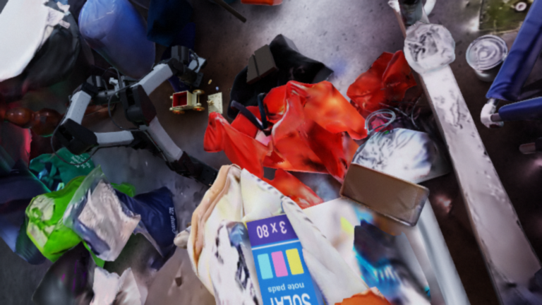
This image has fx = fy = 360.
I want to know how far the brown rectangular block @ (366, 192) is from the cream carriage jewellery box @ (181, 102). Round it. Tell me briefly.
Looks like 1.1 metres.
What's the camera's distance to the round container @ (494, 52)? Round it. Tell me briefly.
1.0 metres.
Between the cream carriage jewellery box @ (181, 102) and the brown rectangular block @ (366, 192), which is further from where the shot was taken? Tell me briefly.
The cream carriage jewellery box sits farther back.
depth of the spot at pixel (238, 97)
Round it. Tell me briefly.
I'd say 1.3 metres.
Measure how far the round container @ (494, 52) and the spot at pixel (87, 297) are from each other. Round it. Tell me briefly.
1.7 metres
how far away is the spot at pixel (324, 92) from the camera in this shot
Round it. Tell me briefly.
Somewhere near 1.0 metres.
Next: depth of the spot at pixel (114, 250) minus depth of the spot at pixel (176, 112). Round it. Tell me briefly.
Just about -0.3 metres.
